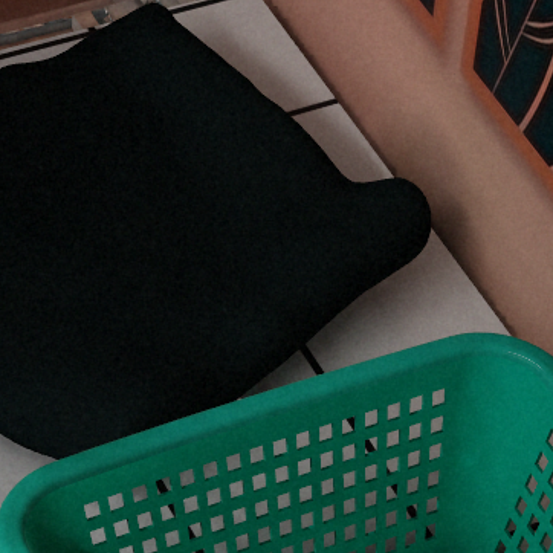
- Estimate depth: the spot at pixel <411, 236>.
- The distance from the camera to the spot at pixel <411, 236> is 1.4 m.
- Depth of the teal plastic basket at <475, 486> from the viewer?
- The range from the camera to the teal plastic basket at <475, 486> is 1.3 m.
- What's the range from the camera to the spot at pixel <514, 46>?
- The range from the camera to the spot at pixel <514, 46> is 1.3 m.
